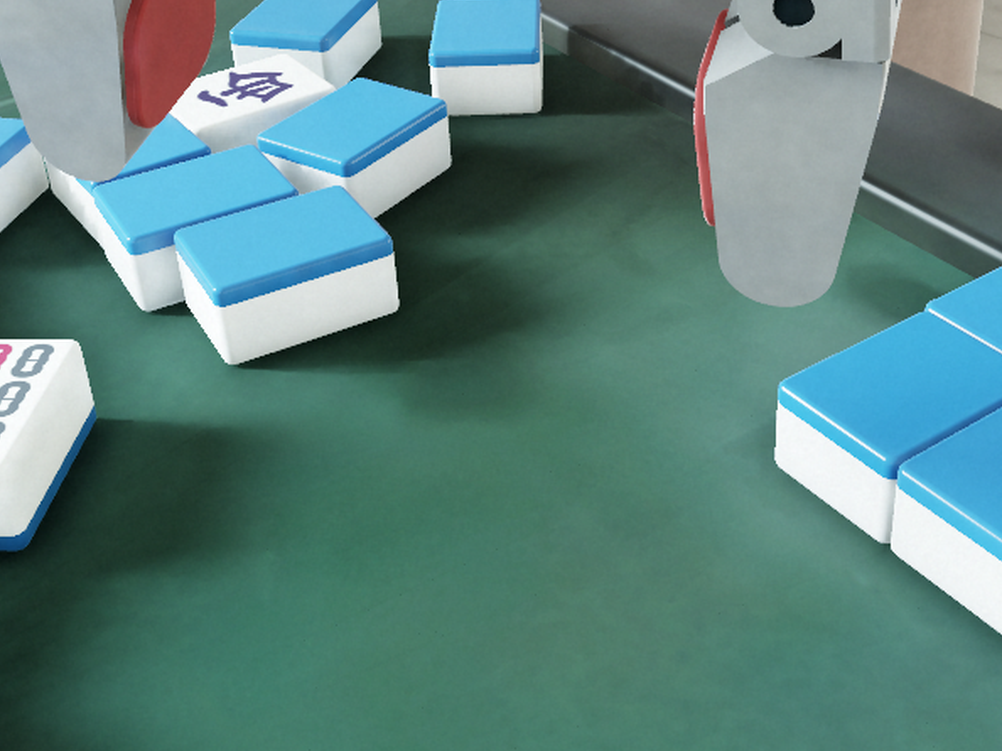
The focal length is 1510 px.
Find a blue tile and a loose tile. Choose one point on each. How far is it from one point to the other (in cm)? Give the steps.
Blue tile: at (508, 76), depth ≈ 46.9 cm
Loose tile: at (240, 184), depth ≈ 39.4 cm
Difference in the image plane ≈ 7.5 cm
Depth difference = 46.9 − 39.4 = 7.5 cm
Total distance = √(difference in the image plane² + depth difference²) = √(7.5² + 7.5²) = 10.6 cm
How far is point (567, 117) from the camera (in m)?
0.47
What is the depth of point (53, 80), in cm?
25.9
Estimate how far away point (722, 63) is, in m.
0.23
